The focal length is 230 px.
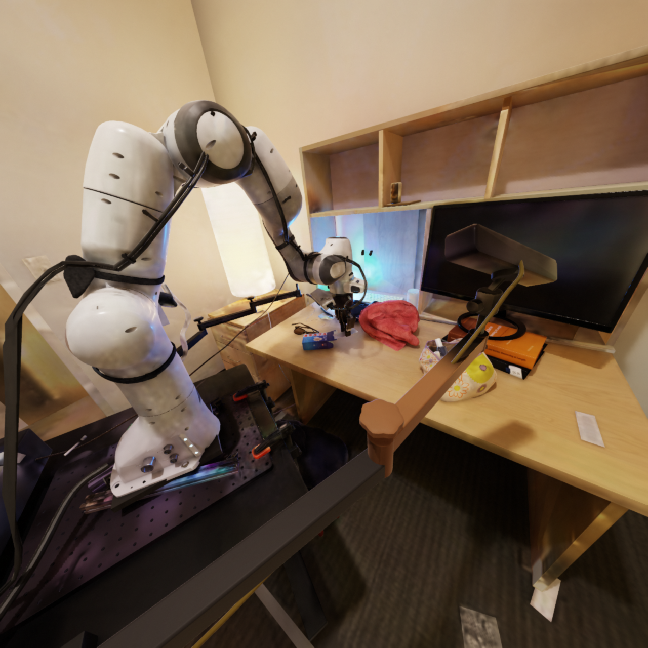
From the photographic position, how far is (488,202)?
72.0cm

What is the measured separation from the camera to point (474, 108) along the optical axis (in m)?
0.740

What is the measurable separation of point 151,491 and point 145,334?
361 mm

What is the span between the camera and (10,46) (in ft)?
2.965

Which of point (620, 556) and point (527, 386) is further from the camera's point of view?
point (620, 556)

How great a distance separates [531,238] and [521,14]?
73.4 centimetres

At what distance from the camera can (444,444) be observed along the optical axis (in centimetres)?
130.0

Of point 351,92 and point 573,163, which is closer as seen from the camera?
point 573,163

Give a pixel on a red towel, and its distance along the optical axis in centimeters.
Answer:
(395, 328), 90.0 centimeters

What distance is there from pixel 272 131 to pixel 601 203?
1550 mm

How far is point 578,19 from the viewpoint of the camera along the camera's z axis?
68.0 centimetres

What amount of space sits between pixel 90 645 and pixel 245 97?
211.2 centimetres

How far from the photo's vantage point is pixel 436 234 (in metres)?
0.875

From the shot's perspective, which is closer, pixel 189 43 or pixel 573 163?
pixel 573 163

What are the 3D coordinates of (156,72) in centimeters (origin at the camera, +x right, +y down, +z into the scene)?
(-91.9, -138.3, 126.1)

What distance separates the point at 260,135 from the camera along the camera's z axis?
43.1 centimetres

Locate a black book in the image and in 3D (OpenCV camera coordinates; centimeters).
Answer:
(503, 365), at (56.4, 13.0, 72.1)

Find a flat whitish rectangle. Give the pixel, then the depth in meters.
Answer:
(589, 434), 0.528 meters

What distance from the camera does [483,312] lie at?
28.4 cm

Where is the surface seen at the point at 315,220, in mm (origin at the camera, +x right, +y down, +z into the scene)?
(-45, -559, 1239)
